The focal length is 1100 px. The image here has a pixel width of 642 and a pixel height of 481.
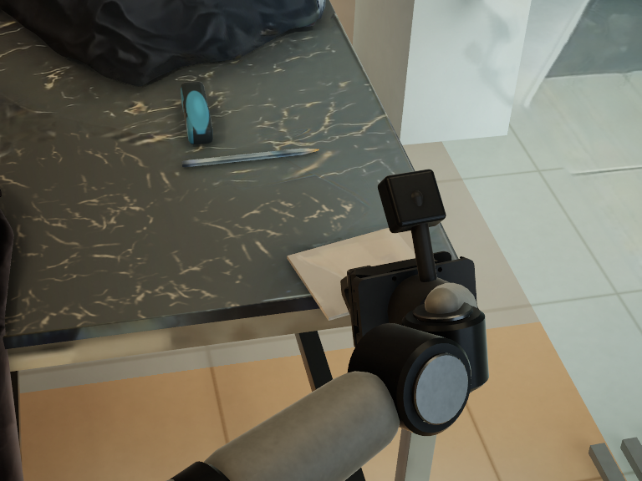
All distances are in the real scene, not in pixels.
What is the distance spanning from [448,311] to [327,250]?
288 millimetres

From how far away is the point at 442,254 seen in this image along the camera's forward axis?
899 mm

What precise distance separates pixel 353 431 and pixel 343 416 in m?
0.01

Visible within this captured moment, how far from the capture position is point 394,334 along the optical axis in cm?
70.9

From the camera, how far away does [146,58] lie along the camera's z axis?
1238mm

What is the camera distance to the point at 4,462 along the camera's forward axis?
3.285 feet

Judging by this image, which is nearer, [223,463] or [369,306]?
[223,463]

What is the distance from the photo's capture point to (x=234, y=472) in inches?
24.65

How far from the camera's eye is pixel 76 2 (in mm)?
1270

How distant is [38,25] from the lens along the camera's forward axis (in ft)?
4.27

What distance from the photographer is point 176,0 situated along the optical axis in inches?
50.18

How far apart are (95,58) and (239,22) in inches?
6.86

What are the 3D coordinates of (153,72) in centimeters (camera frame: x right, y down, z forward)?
(-19.0, -19.1, 124.2)

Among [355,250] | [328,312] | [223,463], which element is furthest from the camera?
[355,250]

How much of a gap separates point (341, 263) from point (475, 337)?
11.18 inches

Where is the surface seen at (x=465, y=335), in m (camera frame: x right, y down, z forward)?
(0.097, 0.064, 0.739)

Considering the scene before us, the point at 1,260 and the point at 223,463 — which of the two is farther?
the point at 1,260
